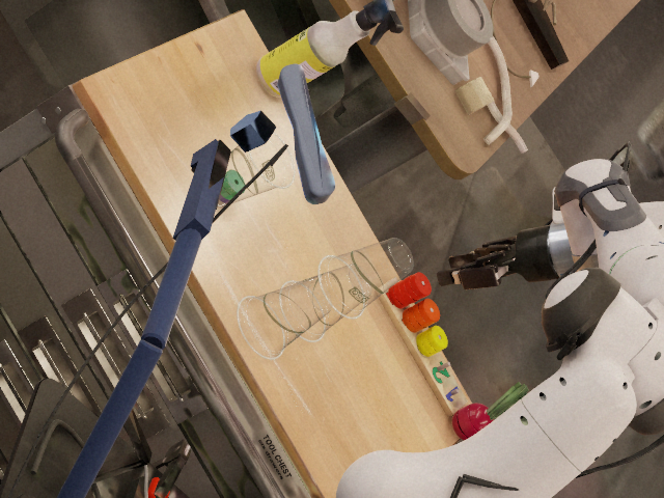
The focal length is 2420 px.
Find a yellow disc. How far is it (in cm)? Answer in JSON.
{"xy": [437, 341], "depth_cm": 353.2}
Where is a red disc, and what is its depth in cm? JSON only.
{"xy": [424, 289], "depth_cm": 352.6}
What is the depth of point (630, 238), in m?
3.019
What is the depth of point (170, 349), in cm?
325.6
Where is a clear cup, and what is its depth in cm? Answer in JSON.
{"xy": [364, 266], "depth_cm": 321.4}
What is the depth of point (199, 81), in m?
3.426
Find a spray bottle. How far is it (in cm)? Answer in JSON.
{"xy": [319, 52], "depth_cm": 347.7}
